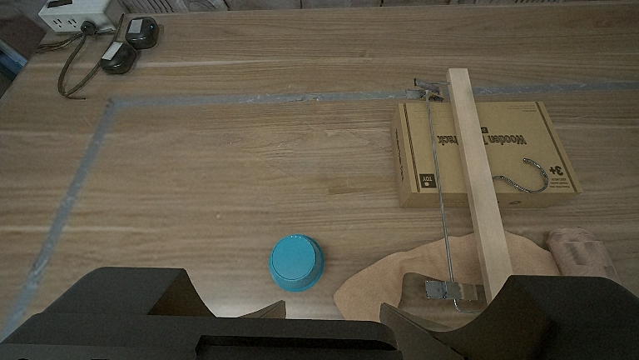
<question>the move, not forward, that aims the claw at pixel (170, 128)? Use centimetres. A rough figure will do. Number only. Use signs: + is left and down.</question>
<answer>(+28, -2)</answer>
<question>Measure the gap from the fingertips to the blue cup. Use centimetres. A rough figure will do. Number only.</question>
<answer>17</answer>
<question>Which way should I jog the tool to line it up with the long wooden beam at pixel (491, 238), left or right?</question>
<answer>right</answer>
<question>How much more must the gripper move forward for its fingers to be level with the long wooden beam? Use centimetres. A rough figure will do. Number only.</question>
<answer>13</answer>
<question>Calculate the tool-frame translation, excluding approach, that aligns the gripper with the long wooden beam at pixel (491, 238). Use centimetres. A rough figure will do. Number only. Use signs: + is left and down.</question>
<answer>(-18, +5)</answer>
